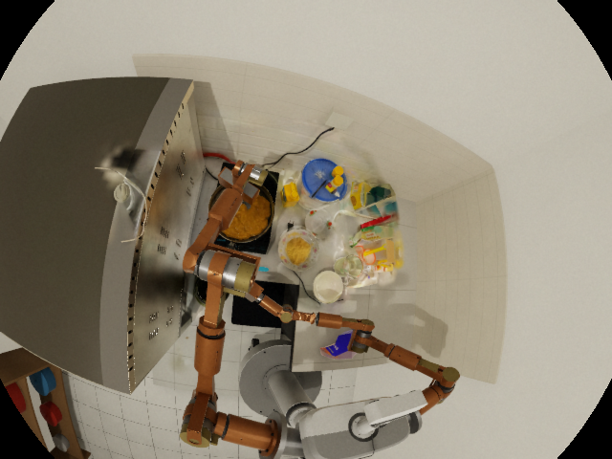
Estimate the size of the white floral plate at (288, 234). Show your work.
Actual size: about 20.4 cm
Edge pixels: (298, 228), (298, 271)
Apparent size = 271 - 228 = 43 px
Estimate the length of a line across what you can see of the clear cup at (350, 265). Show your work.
Actual size: about 13.5 cm
Edge pixels: (337, 274), (361, 259)
Apparent size = sqrt((361 - 337)^2 + (274 - 259)^2) = 28 px
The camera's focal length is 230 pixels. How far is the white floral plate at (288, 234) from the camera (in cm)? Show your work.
Depth = focal length * actual size / apparent size = 230 * 20.4 / 43 = 109.1 cm
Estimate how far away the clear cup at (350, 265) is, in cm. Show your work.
Depth = focal length * actual size / apparent size = 230 * 13.5 / 28 = 110.9 cm
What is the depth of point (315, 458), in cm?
36.5
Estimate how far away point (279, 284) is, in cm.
170.8
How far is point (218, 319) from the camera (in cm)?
44.1
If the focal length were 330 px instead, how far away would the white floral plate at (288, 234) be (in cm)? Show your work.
Depth = focal length * actual size / apparent size = 330 * 20.4 / 43 = 156.6 cm
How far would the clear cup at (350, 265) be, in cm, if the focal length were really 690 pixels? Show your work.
Depth = focal length * actual size / apparent size = 690 * 13.5 / 28 = 332.7 cm
